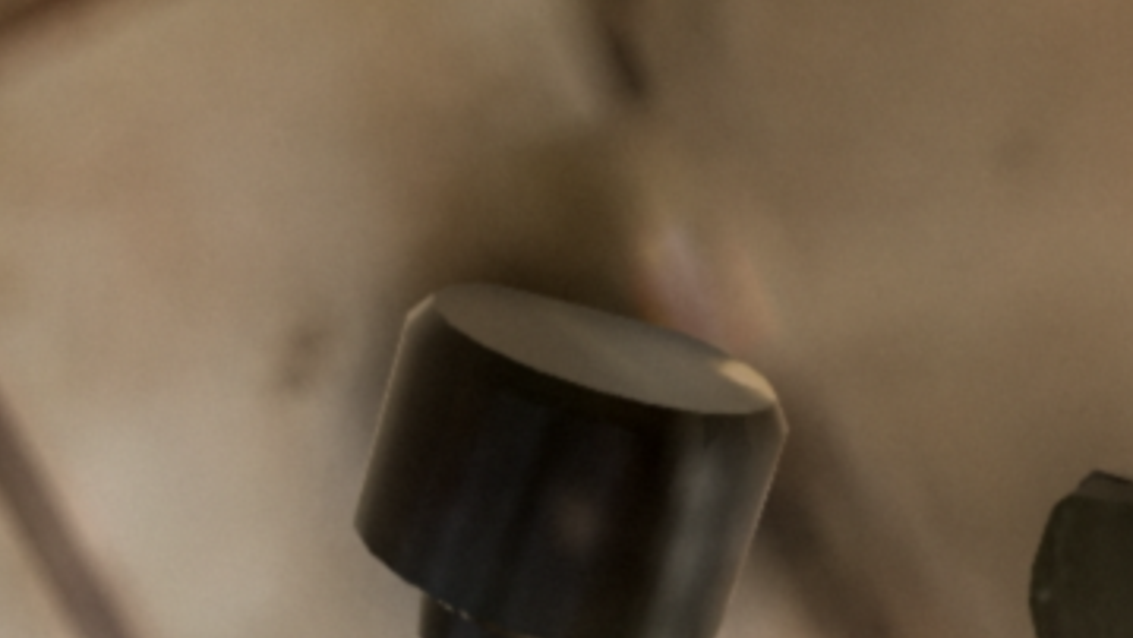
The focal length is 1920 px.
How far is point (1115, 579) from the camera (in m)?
0.11
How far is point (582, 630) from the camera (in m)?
0.14
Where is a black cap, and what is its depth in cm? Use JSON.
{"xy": [528, 418], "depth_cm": 13.9}
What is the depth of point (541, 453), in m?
0.14
